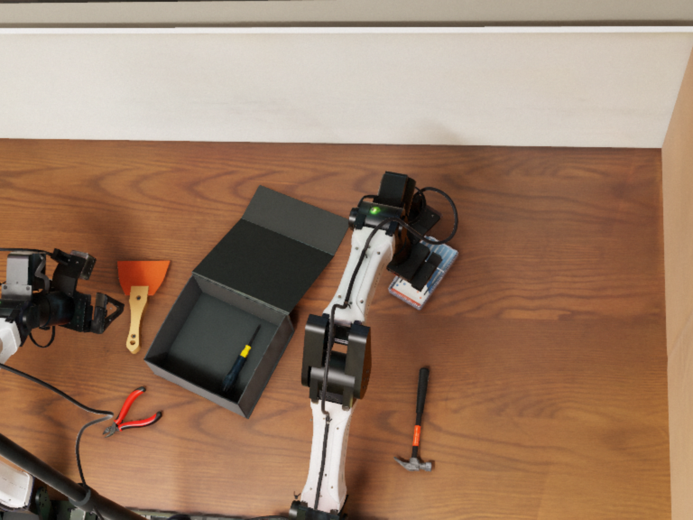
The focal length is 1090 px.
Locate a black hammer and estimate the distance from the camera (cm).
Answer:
(420, 400), 190.2 cm

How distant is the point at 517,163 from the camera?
82.01 inches

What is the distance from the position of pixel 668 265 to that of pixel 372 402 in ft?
1.865

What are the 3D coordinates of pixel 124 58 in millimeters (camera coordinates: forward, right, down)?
(1937, -395, -360)

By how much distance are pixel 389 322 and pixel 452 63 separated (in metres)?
0.473

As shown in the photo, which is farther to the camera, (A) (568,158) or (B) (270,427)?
(A) (568,158)

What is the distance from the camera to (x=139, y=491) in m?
1.905

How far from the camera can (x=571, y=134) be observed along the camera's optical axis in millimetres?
2044

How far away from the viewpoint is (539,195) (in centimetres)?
205.1

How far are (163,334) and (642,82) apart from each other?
3.089ft

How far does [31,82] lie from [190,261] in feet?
1.474

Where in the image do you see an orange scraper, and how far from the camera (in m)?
(145, 278), 2.056 m

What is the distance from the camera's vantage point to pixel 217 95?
79.62 inches

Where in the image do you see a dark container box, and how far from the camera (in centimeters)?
[195,353], 199.4 centimeters

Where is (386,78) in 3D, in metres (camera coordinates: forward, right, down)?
(1.927, 0.070, -0.320)

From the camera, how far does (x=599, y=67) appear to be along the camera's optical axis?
1.847 m

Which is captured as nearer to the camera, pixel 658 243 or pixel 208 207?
pixel 658 243

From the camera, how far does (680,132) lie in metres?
1.855

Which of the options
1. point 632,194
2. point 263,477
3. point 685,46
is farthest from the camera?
point 632,194

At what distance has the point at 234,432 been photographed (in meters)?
1.930
